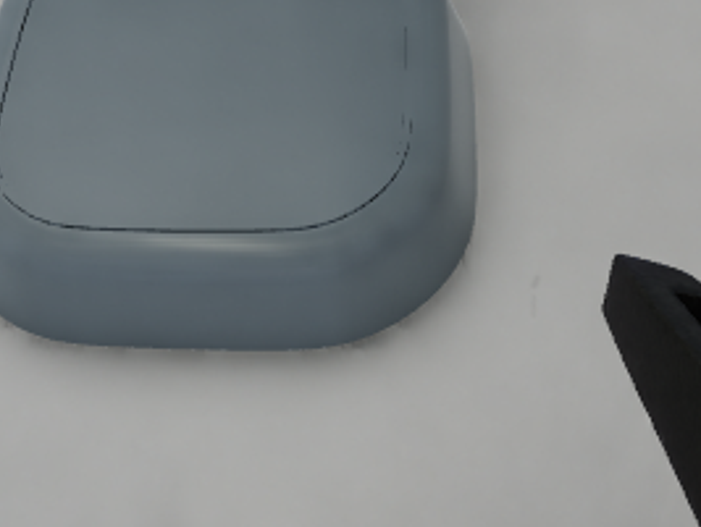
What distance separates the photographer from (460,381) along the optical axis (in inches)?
8.61

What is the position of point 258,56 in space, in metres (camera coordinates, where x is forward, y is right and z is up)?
(0.239, -0.022, 0.050)

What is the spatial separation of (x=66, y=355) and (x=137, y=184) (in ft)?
0.142

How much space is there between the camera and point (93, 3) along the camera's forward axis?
0.820 feet

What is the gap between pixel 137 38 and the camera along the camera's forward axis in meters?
0.243

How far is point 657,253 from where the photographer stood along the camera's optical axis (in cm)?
23.6

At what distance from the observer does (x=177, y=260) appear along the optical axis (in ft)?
0.687

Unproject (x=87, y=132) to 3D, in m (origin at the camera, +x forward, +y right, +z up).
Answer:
(0.227, -0.061, 0.030)

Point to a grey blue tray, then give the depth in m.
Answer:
(158,163), 0.222 m

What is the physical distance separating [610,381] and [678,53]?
99mm

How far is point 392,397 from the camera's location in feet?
0.712

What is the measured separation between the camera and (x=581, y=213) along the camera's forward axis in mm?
242

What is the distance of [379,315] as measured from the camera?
0.221 m
